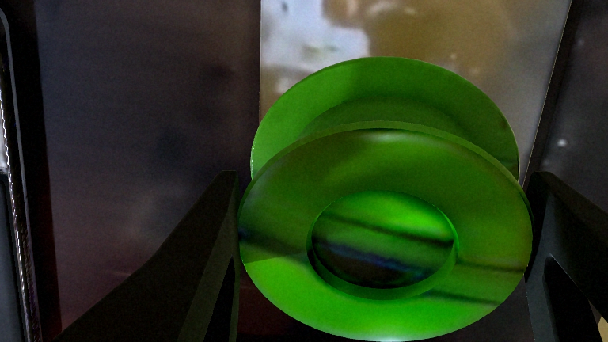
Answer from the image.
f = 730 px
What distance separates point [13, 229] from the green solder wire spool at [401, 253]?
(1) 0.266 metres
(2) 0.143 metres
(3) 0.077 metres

(2)

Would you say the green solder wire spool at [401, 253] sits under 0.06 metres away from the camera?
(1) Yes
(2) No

(2)

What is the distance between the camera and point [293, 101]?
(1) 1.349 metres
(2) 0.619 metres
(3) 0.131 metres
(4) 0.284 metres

(3)

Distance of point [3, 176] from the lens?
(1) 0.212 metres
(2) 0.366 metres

(1)

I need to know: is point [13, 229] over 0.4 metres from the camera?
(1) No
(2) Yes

(1)

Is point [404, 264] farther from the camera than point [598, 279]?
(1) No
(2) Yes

(2)

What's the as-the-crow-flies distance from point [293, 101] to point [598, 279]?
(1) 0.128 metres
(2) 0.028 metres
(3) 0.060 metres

(3)

